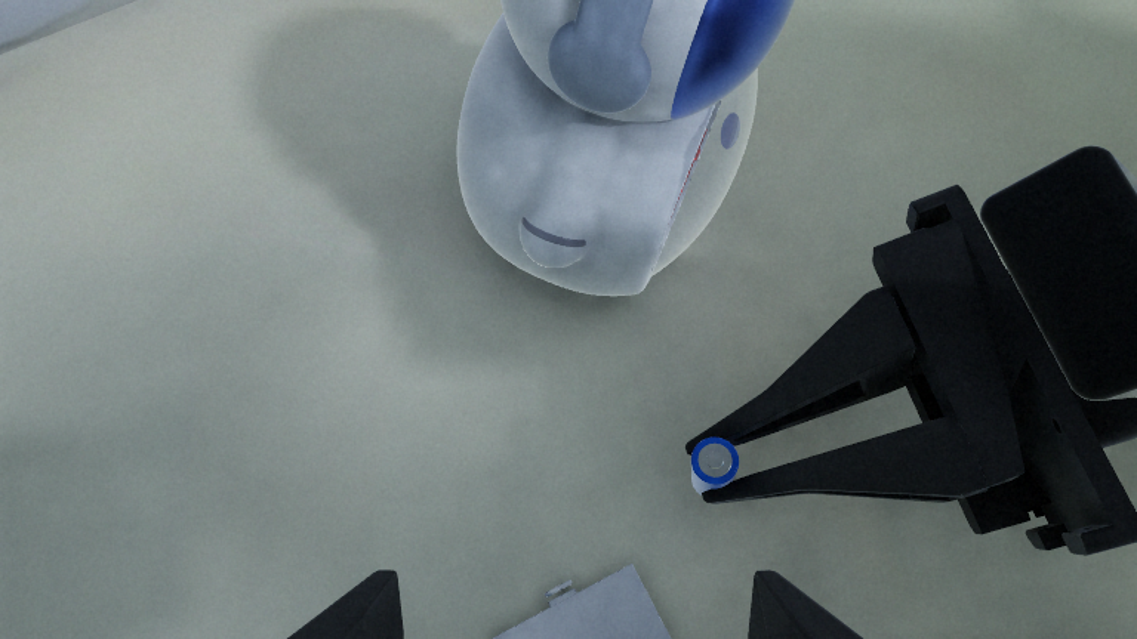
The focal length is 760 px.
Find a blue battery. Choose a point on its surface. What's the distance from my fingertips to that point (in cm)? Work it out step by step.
Where the fingertips would meet: pixel (575, 604), depth: about 11.2 cm
Blue battery: pixel (708, 456), depth: about 22.6 cm
Ahead = object depth - fingertip depth = 22.6 - 11.2 = 11.4 cm
Right of the fingertips: about 4.1 cm
Down from the fingertips: about -0.1 cm
Straight-line distance = sqrt(ahead^2 + right^2 + down^2) = sqrt(11.4^2 + 4.1^2 + (-0.1)^2) = 12.1 cm
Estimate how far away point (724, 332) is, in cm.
33.3
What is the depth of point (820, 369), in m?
0.219
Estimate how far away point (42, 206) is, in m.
0.343
